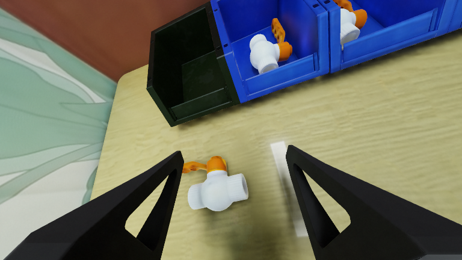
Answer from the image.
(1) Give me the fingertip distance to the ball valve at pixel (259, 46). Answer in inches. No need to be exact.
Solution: 7 in
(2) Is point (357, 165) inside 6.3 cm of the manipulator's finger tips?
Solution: no
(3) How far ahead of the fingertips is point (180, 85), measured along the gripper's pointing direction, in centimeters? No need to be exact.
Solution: 19 cm
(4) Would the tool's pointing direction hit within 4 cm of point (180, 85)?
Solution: no
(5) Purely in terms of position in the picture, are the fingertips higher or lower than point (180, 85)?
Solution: lower
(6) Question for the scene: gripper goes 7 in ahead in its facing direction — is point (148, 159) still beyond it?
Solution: no
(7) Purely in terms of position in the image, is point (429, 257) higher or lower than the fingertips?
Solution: lower
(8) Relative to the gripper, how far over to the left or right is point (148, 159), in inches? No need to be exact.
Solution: left by 6 in
